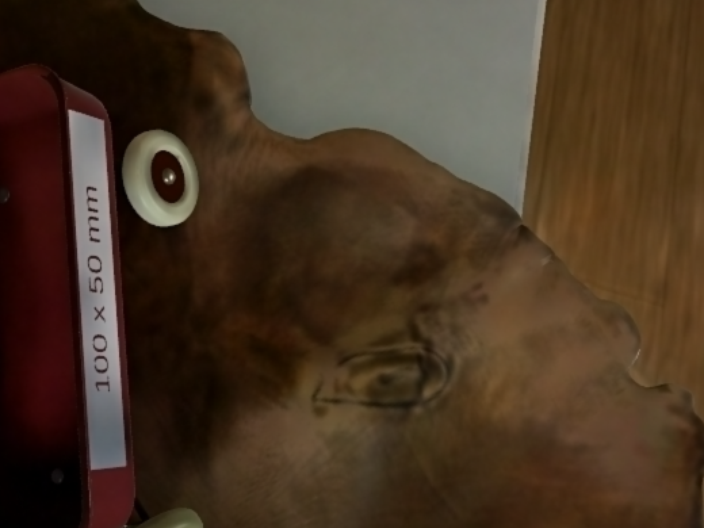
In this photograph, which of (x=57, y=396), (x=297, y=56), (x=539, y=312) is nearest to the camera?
(x=57, y=396)

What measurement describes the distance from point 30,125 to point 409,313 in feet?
0.310

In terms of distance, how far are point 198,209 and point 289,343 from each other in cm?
4.1

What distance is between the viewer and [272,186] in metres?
0.291

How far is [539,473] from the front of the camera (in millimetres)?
287

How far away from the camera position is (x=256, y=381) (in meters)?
0.285

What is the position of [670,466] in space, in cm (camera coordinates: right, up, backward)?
(7.2, -4.6, -27.9)

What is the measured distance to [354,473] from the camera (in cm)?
27.9

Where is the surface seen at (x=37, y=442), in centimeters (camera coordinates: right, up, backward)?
(-6.8, -3.9, -26.7)

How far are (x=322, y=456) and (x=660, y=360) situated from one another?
0.929 metres

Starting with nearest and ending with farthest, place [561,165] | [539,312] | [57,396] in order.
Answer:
[57,396] → [539,312] → [561,165]

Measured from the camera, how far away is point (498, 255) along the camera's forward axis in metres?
0.289

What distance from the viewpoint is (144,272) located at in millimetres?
301

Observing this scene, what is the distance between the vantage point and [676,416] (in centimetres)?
28.4

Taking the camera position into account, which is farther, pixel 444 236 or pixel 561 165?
pixel 561 165

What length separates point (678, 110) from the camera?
1.264 m

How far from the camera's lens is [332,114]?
13.74 inches

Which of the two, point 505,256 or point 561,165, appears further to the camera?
point 561,165

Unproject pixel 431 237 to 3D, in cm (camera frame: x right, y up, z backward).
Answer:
(1.8, 0.6, -28.8)

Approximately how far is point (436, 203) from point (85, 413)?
0.098 metres

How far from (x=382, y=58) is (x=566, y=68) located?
3.049ft

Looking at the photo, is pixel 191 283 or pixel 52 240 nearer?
pixel 52 240

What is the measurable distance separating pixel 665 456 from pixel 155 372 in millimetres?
120
